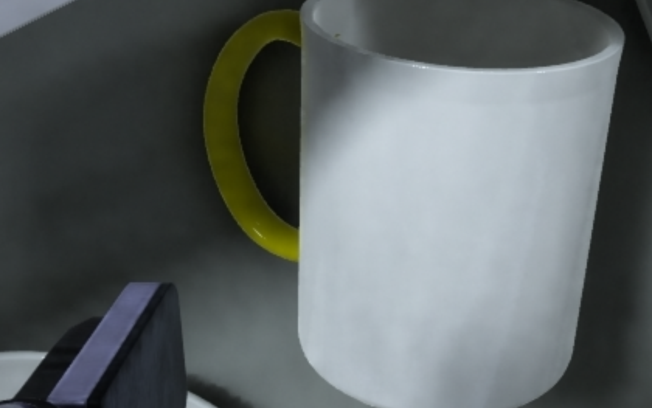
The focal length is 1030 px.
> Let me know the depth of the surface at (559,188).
9.6 inches
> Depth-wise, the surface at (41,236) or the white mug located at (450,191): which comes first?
The white mug located at (450,191)
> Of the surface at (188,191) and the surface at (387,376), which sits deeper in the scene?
The surface at (188,191)
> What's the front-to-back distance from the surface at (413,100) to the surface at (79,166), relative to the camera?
4.2 inches
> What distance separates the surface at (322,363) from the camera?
11.1 inches
